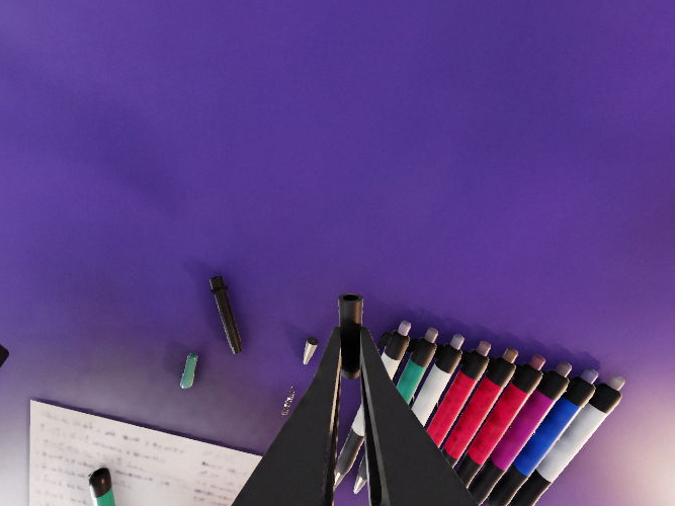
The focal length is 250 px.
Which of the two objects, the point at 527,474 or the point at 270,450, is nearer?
the point at 270,450

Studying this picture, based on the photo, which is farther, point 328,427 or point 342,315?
point 342,315

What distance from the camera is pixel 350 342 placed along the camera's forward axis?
10.8 centimetres

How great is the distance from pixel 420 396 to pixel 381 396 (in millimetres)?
106

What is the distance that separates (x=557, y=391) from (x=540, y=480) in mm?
72

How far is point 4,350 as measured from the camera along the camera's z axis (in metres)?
0.085

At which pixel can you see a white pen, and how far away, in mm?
(393, 339), 149 mm

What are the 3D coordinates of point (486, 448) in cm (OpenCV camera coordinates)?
(9.9, 13.4, 15.3)

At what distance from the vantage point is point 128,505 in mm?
196

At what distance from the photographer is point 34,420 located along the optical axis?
0.618 ft

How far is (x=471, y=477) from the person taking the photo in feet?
0.517

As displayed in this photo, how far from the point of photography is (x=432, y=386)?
150 mm

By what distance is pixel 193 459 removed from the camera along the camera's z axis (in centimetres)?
18.4

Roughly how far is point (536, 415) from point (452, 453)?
0.194 feet

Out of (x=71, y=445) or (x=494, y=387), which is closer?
(x=494, y=387)

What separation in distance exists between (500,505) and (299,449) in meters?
0.208

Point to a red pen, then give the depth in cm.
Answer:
(508, 406), 14.9 cm

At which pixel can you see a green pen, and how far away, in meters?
[423, 345], 0.147 meters

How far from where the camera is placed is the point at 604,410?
0.467 ft

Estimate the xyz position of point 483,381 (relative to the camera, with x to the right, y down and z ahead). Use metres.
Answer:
(0.095, 0.087, 0.153)
